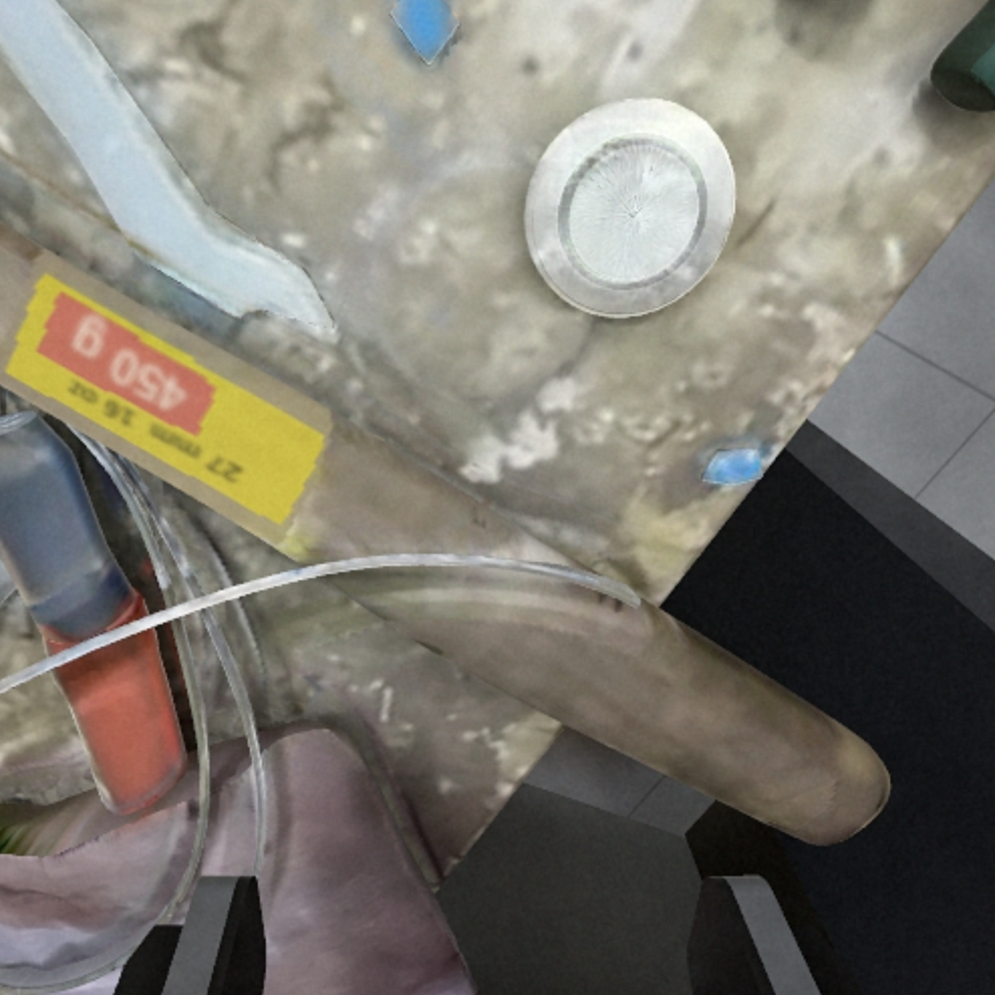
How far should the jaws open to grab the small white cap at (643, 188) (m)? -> 0.039
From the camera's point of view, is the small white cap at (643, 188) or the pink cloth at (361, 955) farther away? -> pink cloth
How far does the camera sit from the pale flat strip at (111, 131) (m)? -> 0.136
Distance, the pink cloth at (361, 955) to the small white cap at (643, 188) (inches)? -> 8.2
